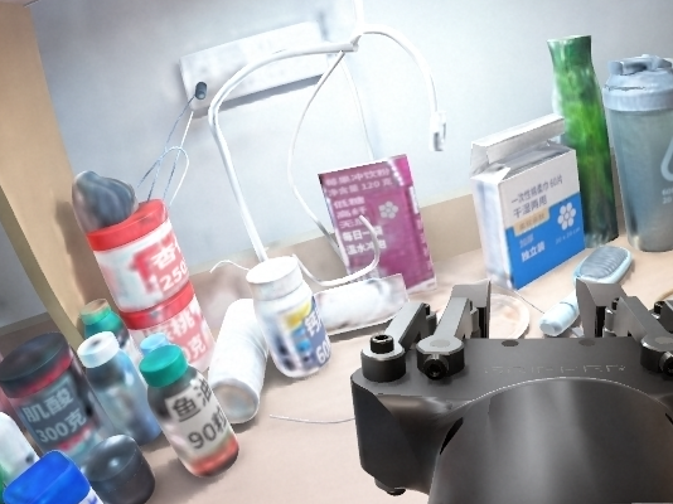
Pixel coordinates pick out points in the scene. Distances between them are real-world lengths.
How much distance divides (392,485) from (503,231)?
0.472m

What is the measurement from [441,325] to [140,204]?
1.809 feet

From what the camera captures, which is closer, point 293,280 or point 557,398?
point 557,398

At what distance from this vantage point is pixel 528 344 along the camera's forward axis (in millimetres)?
135

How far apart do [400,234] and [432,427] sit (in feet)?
1.702

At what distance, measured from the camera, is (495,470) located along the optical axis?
70mm

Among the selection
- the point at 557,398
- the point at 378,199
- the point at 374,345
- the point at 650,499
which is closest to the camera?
the point at 650,499

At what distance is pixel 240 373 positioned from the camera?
0.505 meters

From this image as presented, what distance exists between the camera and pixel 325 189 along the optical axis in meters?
0.610

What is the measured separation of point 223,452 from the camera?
45.1 centimetres

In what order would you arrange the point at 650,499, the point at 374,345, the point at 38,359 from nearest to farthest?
1. the point at 650,499
2. the point at 374,345
3. the point at 38,359

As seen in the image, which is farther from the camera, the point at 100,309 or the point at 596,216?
the point at 596,216

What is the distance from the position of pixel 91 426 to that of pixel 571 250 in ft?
1.815

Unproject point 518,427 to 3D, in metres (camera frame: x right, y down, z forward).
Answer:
(0.026, 0.027, 0.078)

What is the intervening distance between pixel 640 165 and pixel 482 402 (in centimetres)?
53.7

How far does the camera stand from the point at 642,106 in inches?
19.39

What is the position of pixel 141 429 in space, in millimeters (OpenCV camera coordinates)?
(-197, 169, 515)

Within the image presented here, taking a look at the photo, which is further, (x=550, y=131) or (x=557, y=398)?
(x=550, y=131)

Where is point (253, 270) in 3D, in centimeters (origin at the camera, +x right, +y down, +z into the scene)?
(-8.2, 1.8, 55.0)

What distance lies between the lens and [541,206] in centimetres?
57.1

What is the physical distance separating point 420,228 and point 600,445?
0.551 meters

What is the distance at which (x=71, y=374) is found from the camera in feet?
1.603

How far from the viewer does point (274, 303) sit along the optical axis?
526 millimetres
